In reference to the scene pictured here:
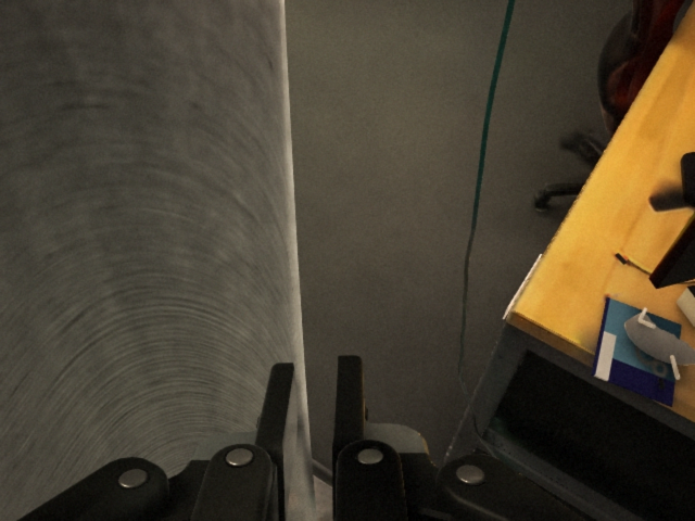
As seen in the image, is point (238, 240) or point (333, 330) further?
point (333, 330)

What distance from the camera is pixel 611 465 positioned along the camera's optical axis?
1.561 meters

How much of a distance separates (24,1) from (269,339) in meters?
0.105

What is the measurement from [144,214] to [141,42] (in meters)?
0.057

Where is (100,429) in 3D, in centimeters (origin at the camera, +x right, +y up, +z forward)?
(-9.1, -6.2, 25.0)

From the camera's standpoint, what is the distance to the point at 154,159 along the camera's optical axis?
17.0cm

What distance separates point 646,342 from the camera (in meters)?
1.182

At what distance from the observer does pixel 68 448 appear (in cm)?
23.5

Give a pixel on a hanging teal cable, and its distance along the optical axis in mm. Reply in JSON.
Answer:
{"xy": [505, 29], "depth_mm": 607}

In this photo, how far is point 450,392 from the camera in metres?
2.007

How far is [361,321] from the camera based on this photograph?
2138 millimetres

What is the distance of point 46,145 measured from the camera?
0.164 m

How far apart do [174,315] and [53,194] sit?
6.5 centimetres

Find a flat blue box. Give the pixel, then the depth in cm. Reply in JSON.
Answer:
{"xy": [631, 351], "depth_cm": 120.5}

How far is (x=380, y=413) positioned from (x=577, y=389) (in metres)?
0.673

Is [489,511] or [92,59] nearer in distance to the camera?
[489,511]

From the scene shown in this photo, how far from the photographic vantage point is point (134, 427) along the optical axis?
26.9 cm

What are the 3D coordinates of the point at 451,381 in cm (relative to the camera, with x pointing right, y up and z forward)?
(30.9, -36.1, 202.8)

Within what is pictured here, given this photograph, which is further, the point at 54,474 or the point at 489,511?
the point at 54,474
